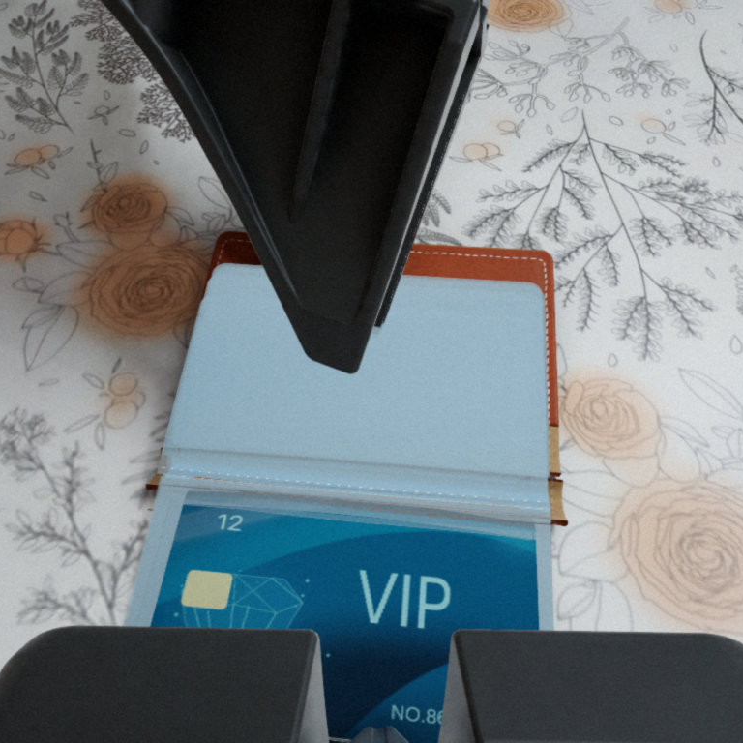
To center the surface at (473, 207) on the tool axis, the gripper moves 32 mm right and 74 mm up.
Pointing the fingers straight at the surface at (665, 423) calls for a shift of 77 mm right and 33 mm up.
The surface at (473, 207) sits 174 mm from the gripper's fingertips.
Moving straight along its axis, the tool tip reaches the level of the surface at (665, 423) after 76 mm.
